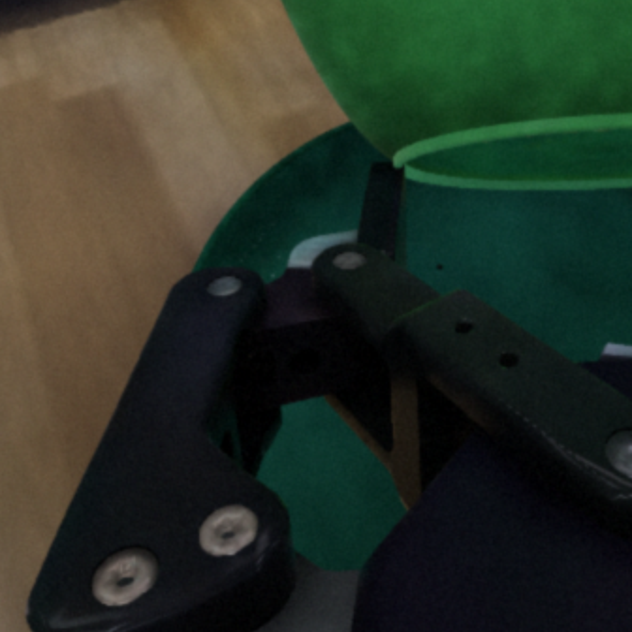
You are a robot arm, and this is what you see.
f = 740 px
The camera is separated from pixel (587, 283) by 23.3 cm.
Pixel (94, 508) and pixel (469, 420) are 4.9 cm apart.
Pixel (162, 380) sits 9.9 cm from the camera.
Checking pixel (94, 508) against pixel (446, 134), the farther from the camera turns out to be pixel (446, 134).
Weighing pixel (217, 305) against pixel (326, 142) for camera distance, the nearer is pixel (217, 305).
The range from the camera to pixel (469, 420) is 10.7 cm.
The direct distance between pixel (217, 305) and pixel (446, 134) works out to 4.8 cm.
